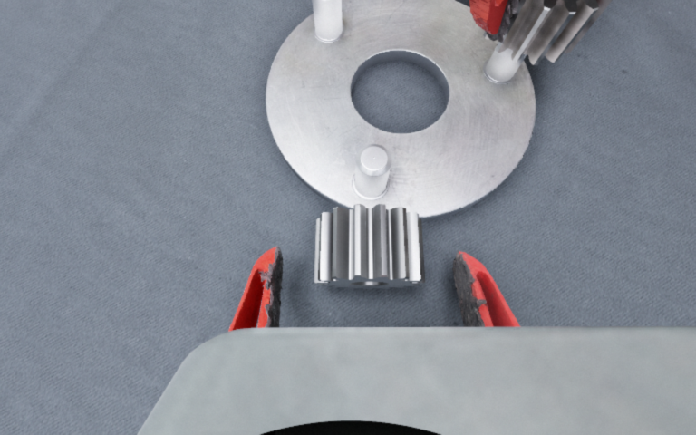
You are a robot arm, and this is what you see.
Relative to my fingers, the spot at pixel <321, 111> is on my left.
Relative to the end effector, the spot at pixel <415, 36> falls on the right.
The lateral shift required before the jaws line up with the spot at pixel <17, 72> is nineteen centimetres to the left.
